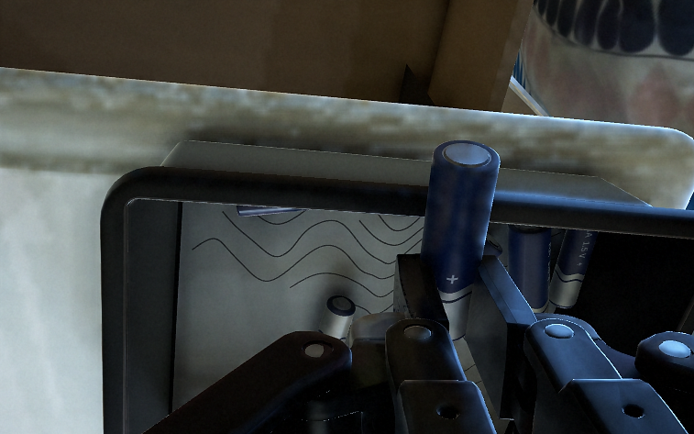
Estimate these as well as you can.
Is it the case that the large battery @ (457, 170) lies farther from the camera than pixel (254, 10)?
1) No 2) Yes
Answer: 1
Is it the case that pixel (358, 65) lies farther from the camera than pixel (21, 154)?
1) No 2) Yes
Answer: 2
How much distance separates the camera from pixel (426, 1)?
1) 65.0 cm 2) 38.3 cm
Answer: 2
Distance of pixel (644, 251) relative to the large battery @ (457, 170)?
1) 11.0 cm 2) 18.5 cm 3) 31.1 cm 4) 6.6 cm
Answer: 1
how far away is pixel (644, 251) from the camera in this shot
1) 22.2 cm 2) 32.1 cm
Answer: 1
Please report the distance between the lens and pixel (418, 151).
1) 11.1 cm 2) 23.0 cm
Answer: 2
